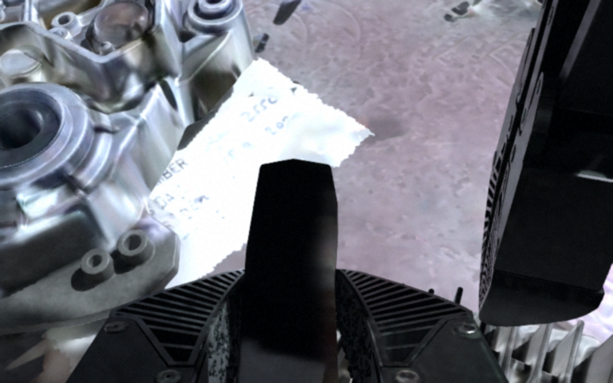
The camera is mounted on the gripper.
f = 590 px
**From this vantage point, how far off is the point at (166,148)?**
It's 278 mm away.

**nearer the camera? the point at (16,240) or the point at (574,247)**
The point at (574,247) is the nearer one.

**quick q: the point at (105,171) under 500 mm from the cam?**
yes

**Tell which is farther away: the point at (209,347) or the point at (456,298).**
My answer is the point at (456,298).

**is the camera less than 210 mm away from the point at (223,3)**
no

